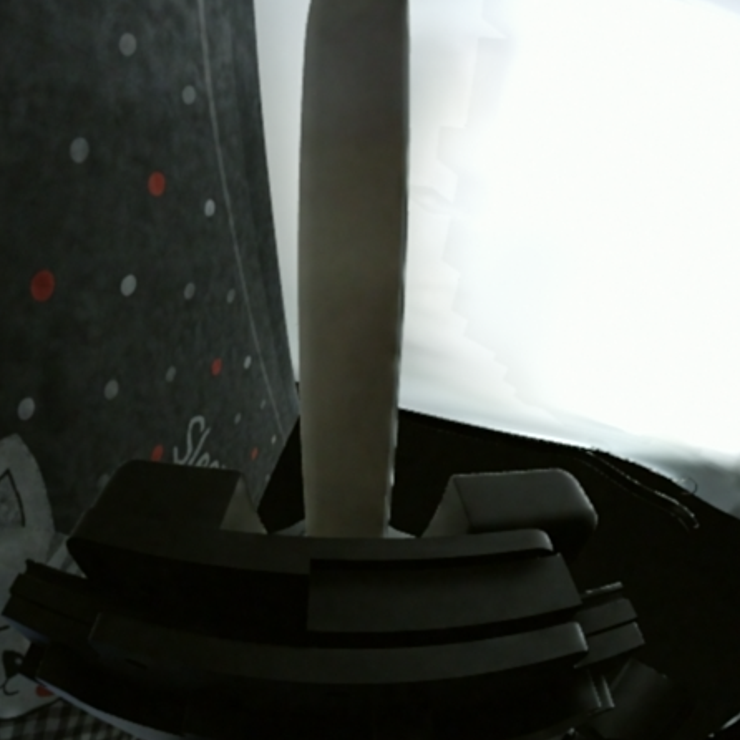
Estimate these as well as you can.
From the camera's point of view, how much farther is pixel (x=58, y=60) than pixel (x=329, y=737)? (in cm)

around 3.6 centimeters

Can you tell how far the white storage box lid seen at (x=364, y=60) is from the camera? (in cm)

around 5.3 centimeters

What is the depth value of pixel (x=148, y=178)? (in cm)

around 13.2 centimeters

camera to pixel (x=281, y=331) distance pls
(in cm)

around 33.1 centimeters

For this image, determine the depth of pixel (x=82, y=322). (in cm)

around 12.1 centimeters

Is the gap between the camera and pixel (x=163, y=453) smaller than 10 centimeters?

no

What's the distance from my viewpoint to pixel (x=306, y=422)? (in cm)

around 7.9 centimeters

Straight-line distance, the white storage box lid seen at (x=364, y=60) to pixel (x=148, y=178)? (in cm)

around 12.5 centimeters

